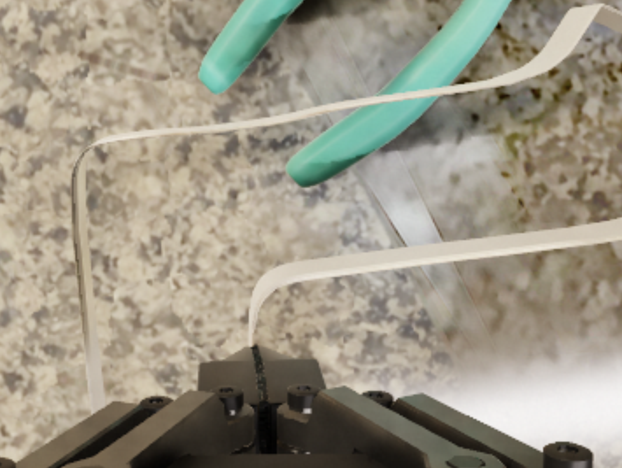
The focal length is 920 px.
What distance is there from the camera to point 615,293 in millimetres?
306

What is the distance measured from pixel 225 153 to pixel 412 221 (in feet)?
0.207

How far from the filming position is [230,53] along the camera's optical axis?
0.262m

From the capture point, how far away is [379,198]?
0.293 meters

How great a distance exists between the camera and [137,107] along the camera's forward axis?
0.921 feet

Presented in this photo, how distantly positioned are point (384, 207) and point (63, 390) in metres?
0.119

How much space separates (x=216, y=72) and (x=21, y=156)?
0.069 meters

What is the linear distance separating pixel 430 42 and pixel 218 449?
15.7 centimetres

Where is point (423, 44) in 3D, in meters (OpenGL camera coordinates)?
(0.034, 0.058, -0.286)

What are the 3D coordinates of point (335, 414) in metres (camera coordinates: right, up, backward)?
(0.004, -0.030, -0.155)

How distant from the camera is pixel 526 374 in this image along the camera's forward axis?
30.8cm

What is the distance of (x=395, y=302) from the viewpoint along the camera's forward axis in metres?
0.299

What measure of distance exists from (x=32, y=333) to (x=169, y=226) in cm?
5.6

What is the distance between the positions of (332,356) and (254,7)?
0.114 metres

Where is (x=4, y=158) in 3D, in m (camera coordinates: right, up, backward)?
(-0.095, 0.023, -0.280)

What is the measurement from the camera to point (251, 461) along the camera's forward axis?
5.76 inches

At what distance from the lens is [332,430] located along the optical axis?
0.515 ft

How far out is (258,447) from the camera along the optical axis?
0.178 m
